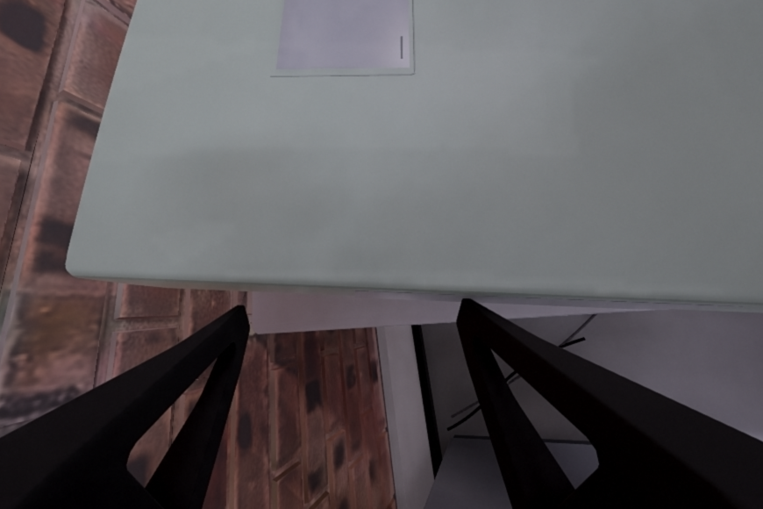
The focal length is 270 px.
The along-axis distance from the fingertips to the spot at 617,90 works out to 30 millimeters.
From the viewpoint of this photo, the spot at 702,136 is 91 millimeters away.
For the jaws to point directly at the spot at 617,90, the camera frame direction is up.
